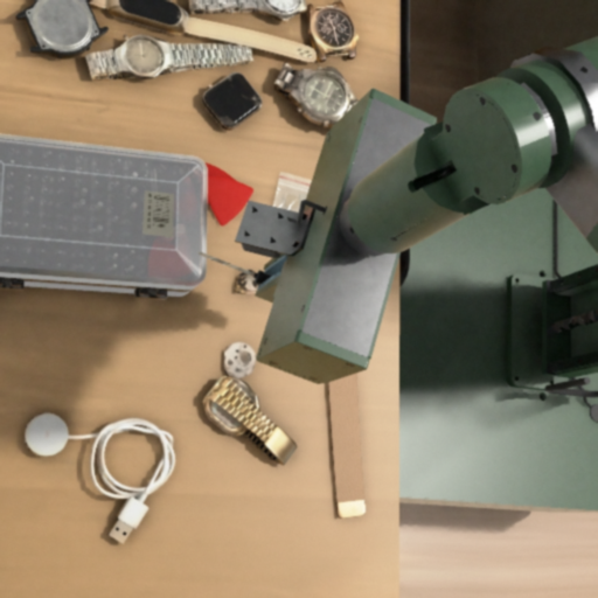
Distance of the beige fitness band at x=138, y=14 relative to the white charger cable at x=37, y=439? Measure in cm.

31.9 centimeters

Distance from the silver watch at x=140, y=51 to the gold bracelet watch at x=237, y=417? Measure in cm.

27.7 centimeters

Let me know the depth of the silver watch at x=140, y=51. Measure in cm.

76.1 centimeters

